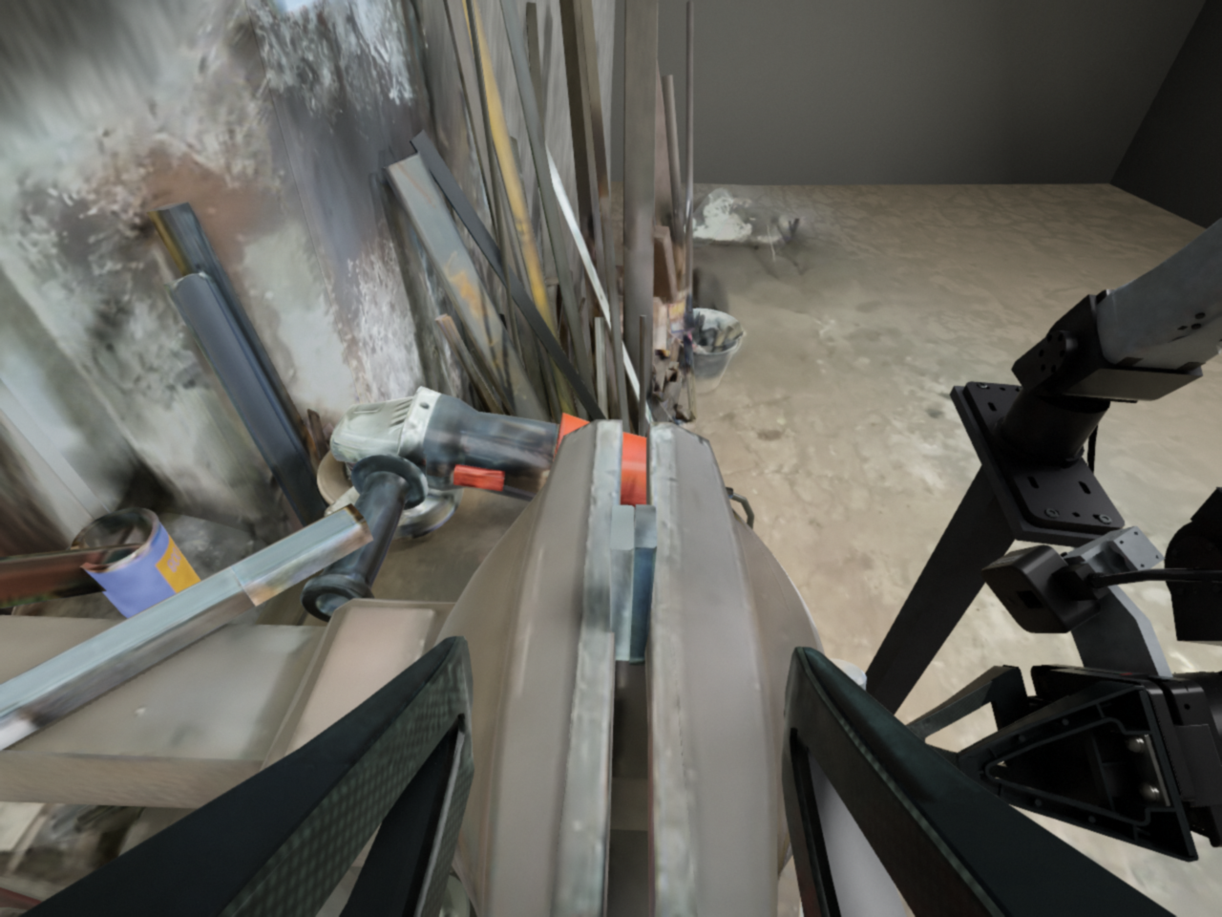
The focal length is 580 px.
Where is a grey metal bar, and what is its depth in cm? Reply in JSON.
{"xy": [49, 681], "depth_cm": 25.3}
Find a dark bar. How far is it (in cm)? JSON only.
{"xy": [456, 200], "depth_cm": 58.5}
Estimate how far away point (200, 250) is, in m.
0.449
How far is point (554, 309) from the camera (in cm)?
105.1
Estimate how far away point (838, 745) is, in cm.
7.1
